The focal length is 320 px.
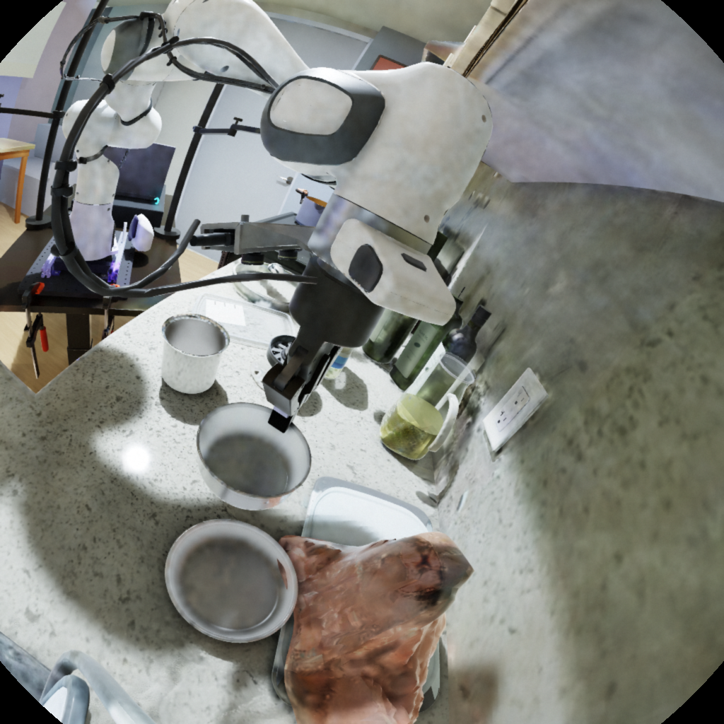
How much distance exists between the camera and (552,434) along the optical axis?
1.096ft

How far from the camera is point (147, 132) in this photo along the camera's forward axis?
19.16 inches

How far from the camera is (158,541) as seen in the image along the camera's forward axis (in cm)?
25.3

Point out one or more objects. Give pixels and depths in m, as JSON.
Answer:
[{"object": "silver bowl", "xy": [233, 438], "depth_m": 0.323}, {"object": "oil jug", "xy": [424, 411], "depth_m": 0.504}, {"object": "steel cup", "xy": [191, 361], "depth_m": 0.396}]

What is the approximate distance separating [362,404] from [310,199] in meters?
1.222

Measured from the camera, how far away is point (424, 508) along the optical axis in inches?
18.70

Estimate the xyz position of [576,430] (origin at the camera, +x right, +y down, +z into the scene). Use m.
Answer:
(0.239, 0.076, 0.300)

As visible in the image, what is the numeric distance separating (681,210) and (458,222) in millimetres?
1013

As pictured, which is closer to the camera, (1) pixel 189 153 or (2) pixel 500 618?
(2) pixel 500 618

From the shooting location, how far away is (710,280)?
173 millimetres

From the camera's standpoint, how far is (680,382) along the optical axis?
0.191 meters

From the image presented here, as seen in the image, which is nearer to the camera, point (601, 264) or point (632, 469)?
point (632, 469)

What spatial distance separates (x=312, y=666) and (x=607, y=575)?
0.269m

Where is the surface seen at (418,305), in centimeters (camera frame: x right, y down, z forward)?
(3.3, -3.4, 18.7)

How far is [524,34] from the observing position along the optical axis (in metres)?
0.167

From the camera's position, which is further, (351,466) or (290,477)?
(351,466)

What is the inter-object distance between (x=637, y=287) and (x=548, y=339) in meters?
0.159

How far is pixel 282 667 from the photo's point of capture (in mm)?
201
